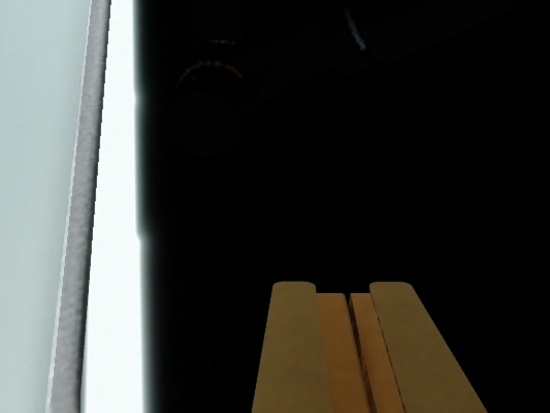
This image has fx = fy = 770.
Query: Tell me which of pixel (231, 41) and pixel (220, 316) sits nearer to the lens.
Result: Pixel (220, 316)
Query: Let me know whether pixel (125, 207) is farther from the camera than 200 mm. (Y/N)
Result: N
Query: Is pixel (95, 355) located more distant from the camera compared to pixel (31, 152)? (Y/N)
Result: N
Query: Under 79 mm from the camera, pixel (359, 84)? (Y/N)
Result: N
Query: the depth at pixel (132, 165)? (Unit: mm)
Result: Approximately 112 mm
Query: How much distance lies between pixel (95, 355) and pixel (231, 41), point to point? (Unit: mm)
Result: Approximately 59 mm
Query: If I drew a straight line from pixel (359, 84) to pixel (31, 152), how long would it be? (Unit: mm)
Result: Approximately 54 mm
Query: Between pixel (132, 165) and pixel (220, 316), what's the distance? (Unit: mm)
Result: Approximately 28 mm
